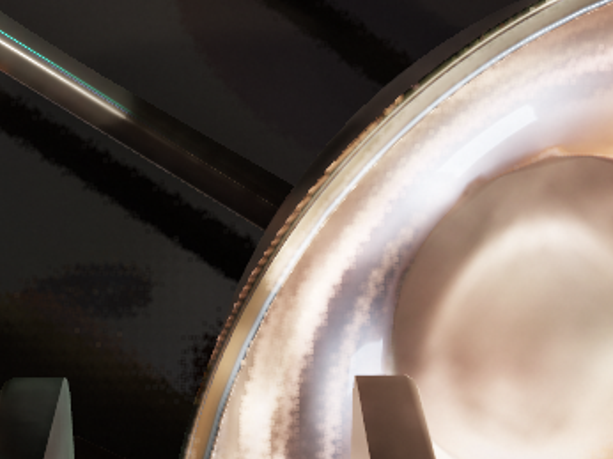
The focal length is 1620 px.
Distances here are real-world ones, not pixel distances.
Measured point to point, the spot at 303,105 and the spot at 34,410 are 119 mm apart.
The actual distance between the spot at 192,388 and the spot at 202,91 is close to 58 mm.
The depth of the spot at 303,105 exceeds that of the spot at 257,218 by 53 mm.
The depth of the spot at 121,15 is 253 mm.
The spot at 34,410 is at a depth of 153 mm.
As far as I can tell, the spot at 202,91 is 261 mm from the camera.
